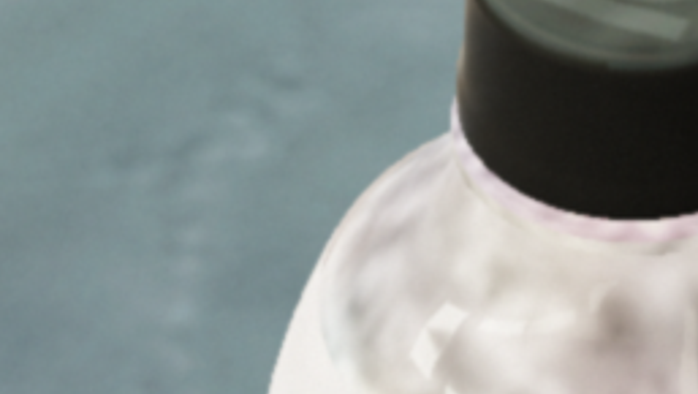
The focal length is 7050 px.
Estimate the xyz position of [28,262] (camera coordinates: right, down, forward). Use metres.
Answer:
(-0.040, 0.008, 0.886)

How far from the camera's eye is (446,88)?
91.1 cm

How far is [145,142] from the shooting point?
0.903 meters

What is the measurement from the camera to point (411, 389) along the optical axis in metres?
0.629

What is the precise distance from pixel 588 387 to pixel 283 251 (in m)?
0.267

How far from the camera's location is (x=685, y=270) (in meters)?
0.622

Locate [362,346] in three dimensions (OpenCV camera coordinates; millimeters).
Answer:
(1, 13, 634)

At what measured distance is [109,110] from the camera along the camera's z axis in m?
0.908

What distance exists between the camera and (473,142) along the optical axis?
621 mm

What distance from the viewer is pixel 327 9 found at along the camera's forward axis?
0.922 m

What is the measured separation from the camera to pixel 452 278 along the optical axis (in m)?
0.629

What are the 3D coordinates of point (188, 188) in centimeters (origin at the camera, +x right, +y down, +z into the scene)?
(-2.0, -0.1, 89.7)

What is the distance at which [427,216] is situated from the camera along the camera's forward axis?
24.98 inches
